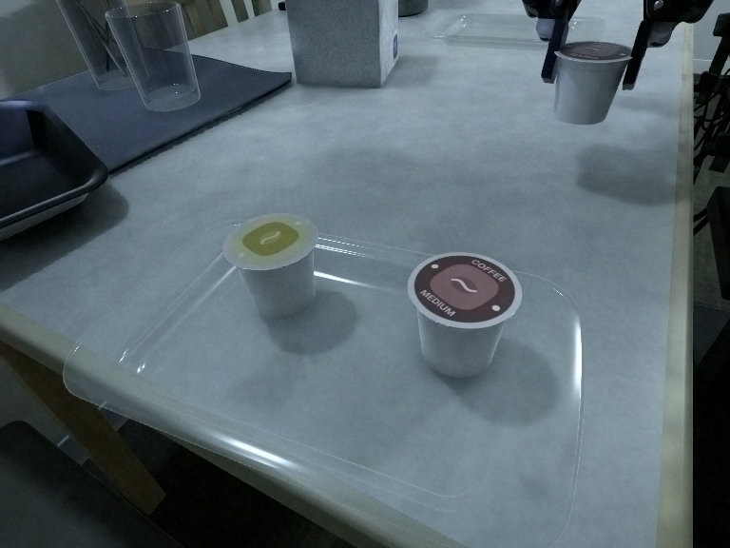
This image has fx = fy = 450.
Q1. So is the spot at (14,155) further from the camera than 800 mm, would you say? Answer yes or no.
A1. no

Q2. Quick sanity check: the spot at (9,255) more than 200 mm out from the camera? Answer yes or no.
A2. yes

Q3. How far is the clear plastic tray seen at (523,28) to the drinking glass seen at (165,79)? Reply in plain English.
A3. roughly 533 mm

